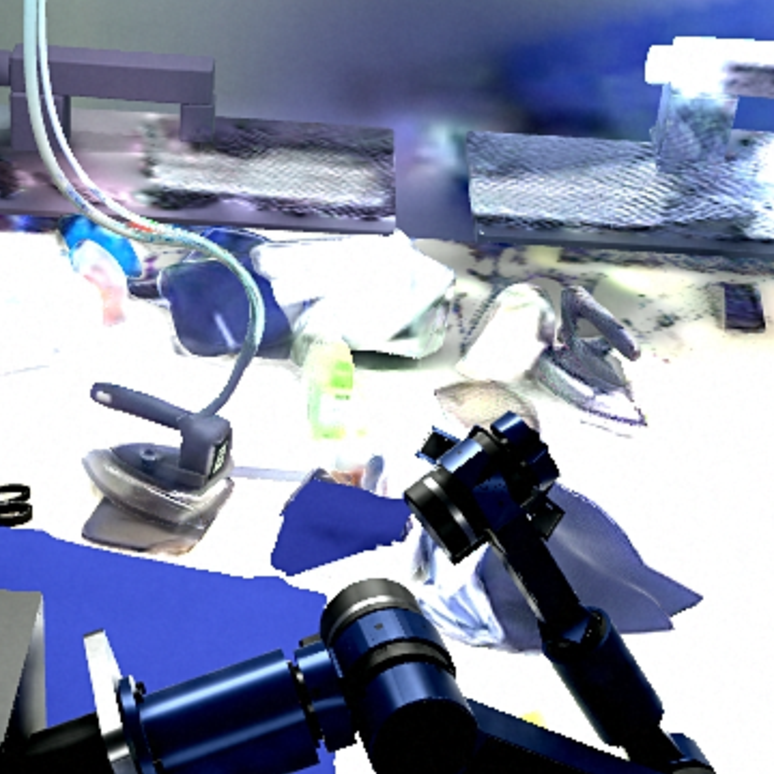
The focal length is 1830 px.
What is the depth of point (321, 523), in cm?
219.0
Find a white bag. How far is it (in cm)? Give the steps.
Position in the image: (377, 269)
Endpoints: (279, 307), (453, 288)
Size in the image = √((453 − 279)² + (307 − 288)²) = 175 px
Actual size ≈ 25.7 cm
Depth = focal length × actual size / size in the image = 1830 × 25.7 / 175 = 268.7 cm
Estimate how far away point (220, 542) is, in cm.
231.4
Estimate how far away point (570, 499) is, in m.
2.328
